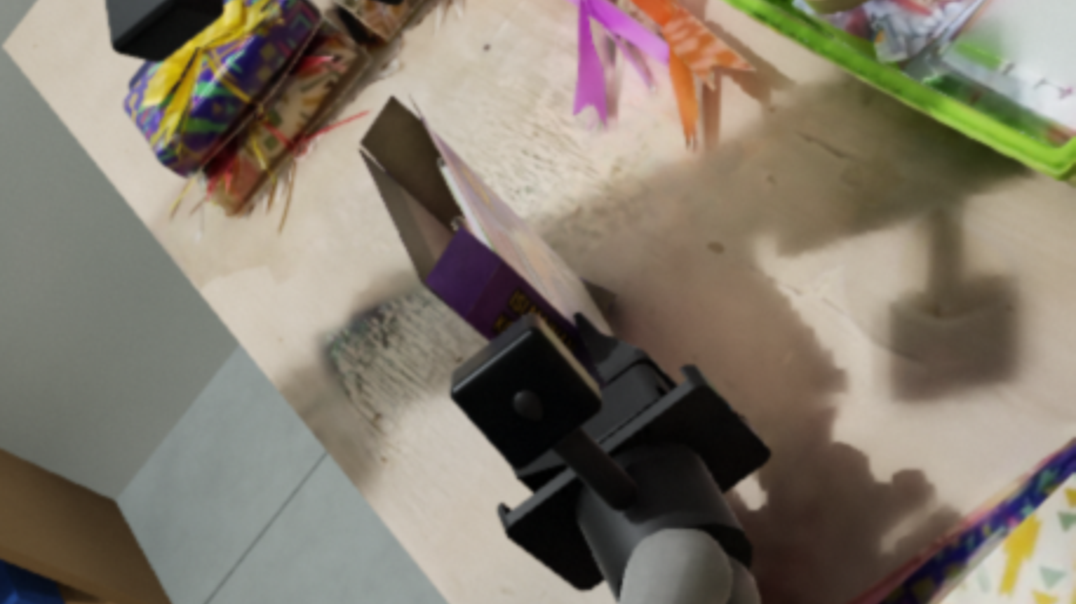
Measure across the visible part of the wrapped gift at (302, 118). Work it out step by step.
Actual size: about 15.0 cm
Edges: (228, 211), (359, 47)
Apparent size = sqrt((359 - 228)^2 + (211 - 47)^2) = 210 px
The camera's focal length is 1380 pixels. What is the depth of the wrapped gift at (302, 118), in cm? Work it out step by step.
Distance from the camera = focal length * actual size / apparent size = 1380 * 15.0 / 210 = 98.6 cm
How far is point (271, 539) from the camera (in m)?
2.043
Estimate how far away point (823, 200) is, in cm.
67.8
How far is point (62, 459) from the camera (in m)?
2.245
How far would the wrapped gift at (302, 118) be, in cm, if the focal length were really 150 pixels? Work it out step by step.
Distance from the camera = focal length * actual size / apparent size = 150 * 15.0 / 210 = 10.7 cm
